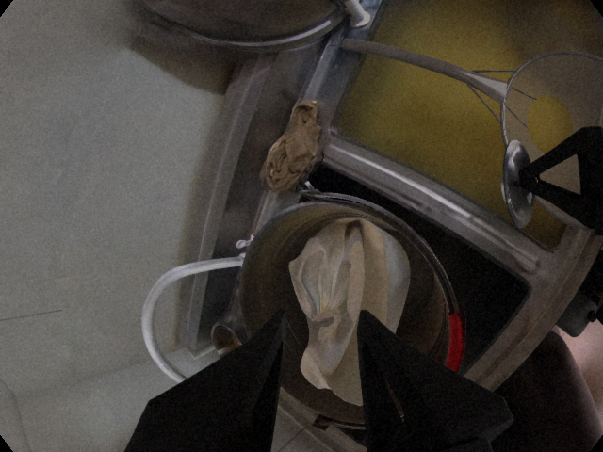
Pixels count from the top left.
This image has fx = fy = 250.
Depth check: is the sink basin at (340, 109) in front of the strainer at (521, 88) from the camera's point of view? Yes or no? Answer: no
closer one? the point at (382, 242) / the white tap spout at (147, 320) Answer: The point at (382, 242).
What depth would a depth sensor at the camera report for the round silver disc at (513, 197)? [mm] Answer: Maybe 163mm.
